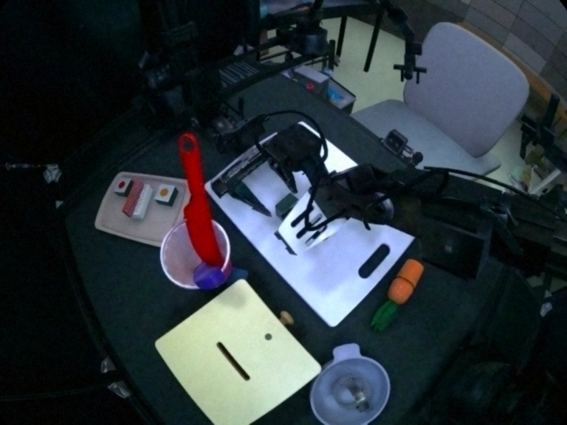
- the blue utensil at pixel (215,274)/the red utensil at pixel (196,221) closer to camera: blue utensil
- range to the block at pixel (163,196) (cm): 42.7
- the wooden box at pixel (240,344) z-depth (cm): 24.5
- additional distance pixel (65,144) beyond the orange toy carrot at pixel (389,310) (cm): 14.2
